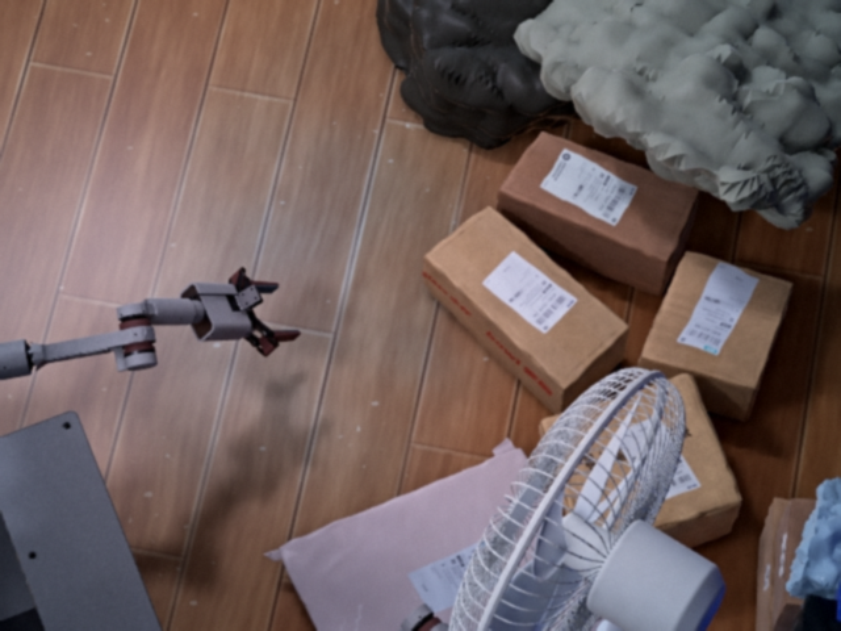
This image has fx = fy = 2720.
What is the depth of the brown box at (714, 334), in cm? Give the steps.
Physical size ≈ 18.4 cm
Edges: (657, 313), (769, 354)
Size in pixels = sqrt((769 - 657)^2 + (354 - 313)^2) = 119 px
Distance = focal length * physical size / size in pixels = 2720 * 18.4 / 119 = 420.6 cm
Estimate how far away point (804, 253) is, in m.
4.411
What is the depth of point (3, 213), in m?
4.430
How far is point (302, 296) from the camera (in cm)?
437.4
